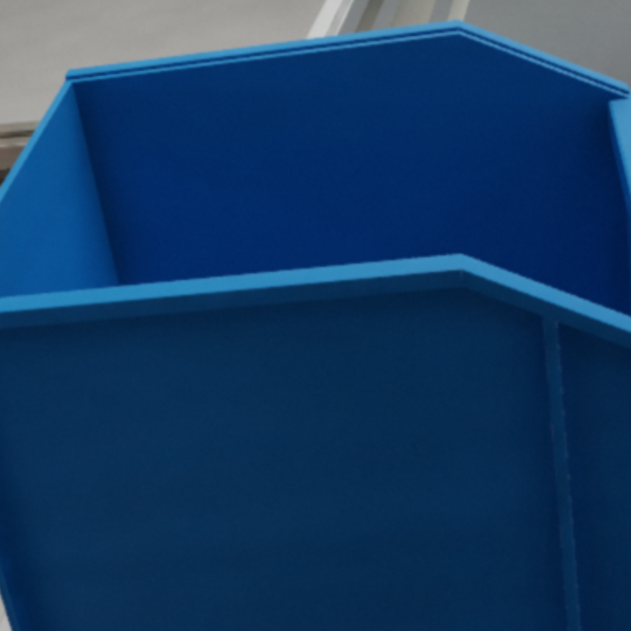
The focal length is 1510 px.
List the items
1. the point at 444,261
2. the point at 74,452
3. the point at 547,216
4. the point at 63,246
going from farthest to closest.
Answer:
the point at 547,216 > the point at 63,246 > the point at 74,452 > the point at 444,261

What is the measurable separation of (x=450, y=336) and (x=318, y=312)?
0.026 metres

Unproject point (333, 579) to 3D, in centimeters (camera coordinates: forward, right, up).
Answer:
(32.7, 0.4, -5.7)

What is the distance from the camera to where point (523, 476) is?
310mm

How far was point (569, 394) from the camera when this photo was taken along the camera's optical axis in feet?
0.983

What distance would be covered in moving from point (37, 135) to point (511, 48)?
0.414 feet

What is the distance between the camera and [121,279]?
443 mm

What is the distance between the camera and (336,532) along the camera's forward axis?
32.1cm

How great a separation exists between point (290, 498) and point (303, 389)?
2.7 cm

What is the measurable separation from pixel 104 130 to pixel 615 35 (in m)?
0.396

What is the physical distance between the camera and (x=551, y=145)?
0.412m

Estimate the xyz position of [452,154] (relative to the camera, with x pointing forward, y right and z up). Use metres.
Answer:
(0.416, 0.037, 0.044)

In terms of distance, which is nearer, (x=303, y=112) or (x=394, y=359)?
(x=394, y=359)

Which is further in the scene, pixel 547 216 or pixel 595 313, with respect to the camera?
pixel 547 216

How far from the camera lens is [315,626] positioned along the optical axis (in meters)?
0.334

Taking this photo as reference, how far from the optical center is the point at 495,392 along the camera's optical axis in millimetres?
301

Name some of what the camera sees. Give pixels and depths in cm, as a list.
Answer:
- blue parts bin [389,328]: 29.6 cm

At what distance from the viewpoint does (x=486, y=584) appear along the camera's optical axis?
0.324 metres
